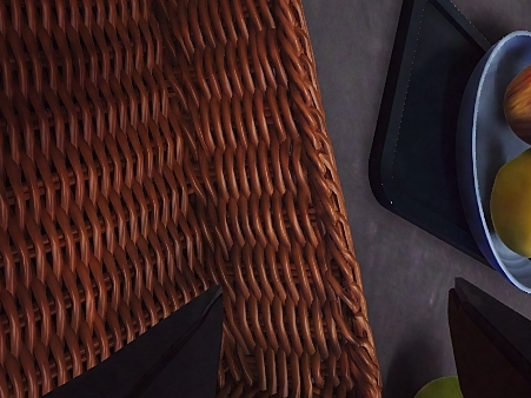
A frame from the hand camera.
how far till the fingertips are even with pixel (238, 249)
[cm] 13.0 centimeters.
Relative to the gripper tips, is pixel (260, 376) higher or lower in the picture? Pixel (260, 376) is lower in the picture.
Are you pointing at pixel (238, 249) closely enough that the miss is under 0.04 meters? No.
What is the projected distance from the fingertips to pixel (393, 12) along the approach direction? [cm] 30.3 centimeters.
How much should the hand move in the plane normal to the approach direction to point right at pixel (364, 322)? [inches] To center pixel (364, 322) on the tool axis, the gripper moves 0.5 inches to the right and 3.0 inches down.
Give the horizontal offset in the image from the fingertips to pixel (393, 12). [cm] Best guess: 4.2 centimeters to the right.
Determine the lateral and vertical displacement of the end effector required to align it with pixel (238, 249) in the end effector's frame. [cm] The in-plane displacement from the gripper axis to pixel (238, 249) amounts to 4.1 centimeters to the left and 4.8 centimeters down.
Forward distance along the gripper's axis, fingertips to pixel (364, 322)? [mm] Roughly 120 millimeters ahead of the tips.
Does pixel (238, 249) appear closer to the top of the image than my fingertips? Yes.
